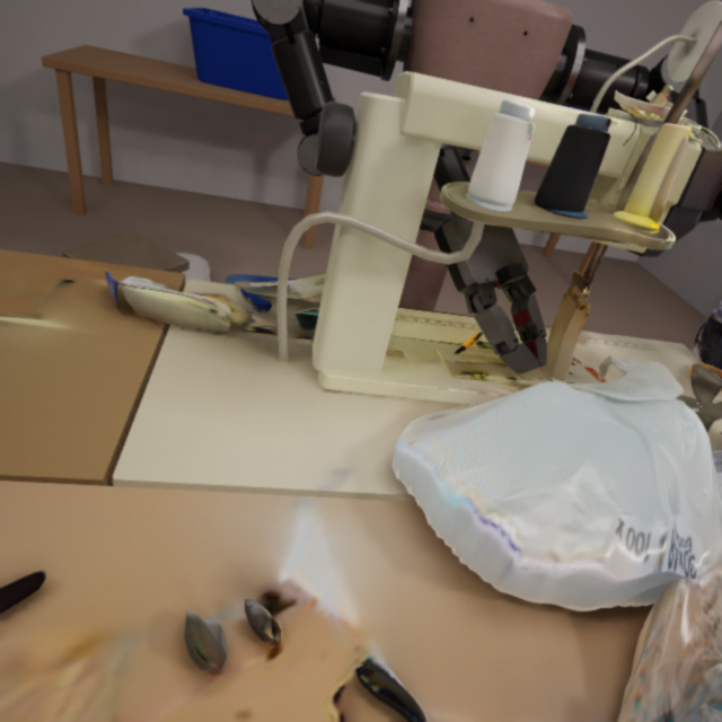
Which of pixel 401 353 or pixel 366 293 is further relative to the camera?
pixel 401 353

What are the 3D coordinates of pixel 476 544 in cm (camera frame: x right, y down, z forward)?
(12.0, 19.0, 52.0)

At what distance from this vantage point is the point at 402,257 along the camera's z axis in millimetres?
691

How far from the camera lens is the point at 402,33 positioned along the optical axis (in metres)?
0.91

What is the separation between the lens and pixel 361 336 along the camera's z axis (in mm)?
742

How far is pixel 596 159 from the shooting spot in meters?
0.56

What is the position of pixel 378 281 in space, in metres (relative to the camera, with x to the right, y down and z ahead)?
(0.024, -0.111, 0.702)

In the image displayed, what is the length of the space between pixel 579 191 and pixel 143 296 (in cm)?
61.9

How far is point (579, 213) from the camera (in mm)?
583

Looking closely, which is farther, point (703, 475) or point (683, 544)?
point (703, 475)

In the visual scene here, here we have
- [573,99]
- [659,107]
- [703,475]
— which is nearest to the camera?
[703,475]

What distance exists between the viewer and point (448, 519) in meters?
0.55

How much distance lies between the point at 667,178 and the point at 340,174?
0.39 m

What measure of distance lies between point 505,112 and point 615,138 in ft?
0.65

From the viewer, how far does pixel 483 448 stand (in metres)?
0.58

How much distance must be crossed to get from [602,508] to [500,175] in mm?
370

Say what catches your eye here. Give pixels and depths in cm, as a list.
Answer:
- slim black bar (15, 589): 44.0 cm
- thread cone (511, 132): 52.7 cm
- small dark grey fragment (203, 634): 43.0 cm
- white plastic bag (604, 463): 55.5 cm

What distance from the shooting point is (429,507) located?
0.58 m
